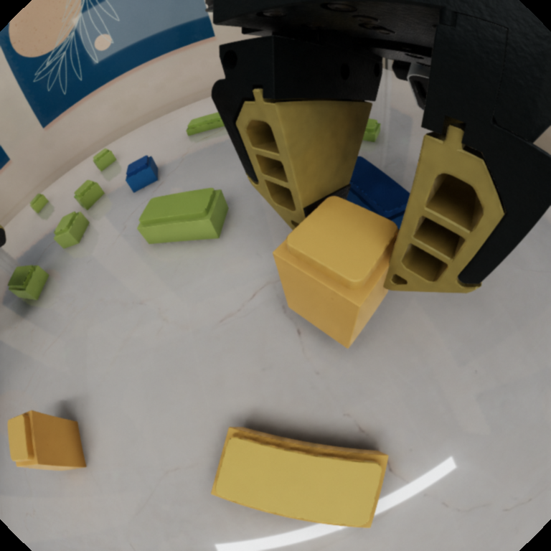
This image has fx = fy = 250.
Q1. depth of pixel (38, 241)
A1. Close to 25 cm.

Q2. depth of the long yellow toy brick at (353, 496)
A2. Close to 6 cm.

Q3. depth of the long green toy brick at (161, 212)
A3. Close to 17 cm.

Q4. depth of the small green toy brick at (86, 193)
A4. Close to 24 cm.

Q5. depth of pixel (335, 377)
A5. Close to 11 cm.

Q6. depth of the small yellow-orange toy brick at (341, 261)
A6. Close to 7 cm.

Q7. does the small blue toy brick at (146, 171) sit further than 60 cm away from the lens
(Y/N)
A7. N

